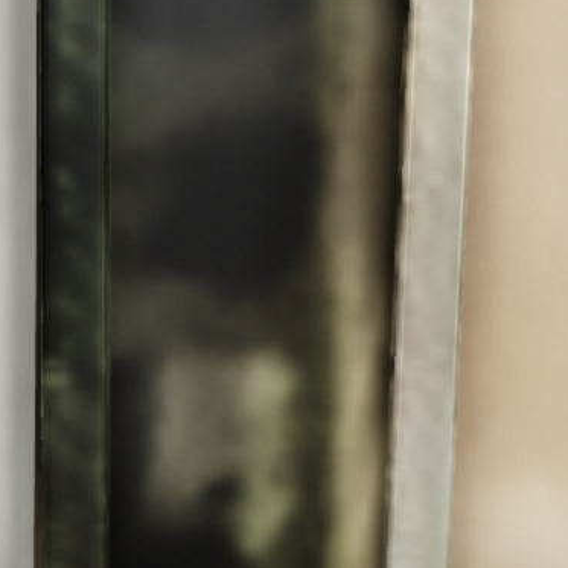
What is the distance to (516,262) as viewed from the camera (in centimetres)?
14.1

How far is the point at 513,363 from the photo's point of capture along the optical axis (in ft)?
0.468

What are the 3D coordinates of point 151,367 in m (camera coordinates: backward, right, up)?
(-0.126, -0.013, -0.008)

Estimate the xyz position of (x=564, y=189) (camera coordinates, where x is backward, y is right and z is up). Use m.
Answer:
(-0.141, 0.029, 0.010)

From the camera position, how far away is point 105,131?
0.399ft

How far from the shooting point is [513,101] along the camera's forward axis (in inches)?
5.49

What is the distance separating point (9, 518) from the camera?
0.133 meters

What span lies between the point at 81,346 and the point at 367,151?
3.2 cm

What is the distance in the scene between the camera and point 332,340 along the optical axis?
0.416ft

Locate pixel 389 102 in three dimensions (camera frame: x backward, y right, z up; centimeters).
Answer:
(-12.5, 1.0, 1.7)

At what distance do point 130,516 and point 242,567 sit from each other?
0.012 meters

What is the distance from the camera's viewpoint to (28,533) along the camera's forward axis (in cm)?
13.5

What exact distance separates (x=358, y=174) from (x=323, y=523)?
3.4 cm

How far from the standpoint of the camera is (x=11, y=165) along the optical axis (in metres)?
0.128

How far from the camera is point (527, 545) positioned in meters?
0.145

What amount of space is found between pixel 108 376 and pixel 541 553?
0.053 meters

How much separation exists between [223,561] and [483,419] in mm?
33

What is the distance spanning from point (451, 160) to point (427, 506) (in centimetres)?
3.3
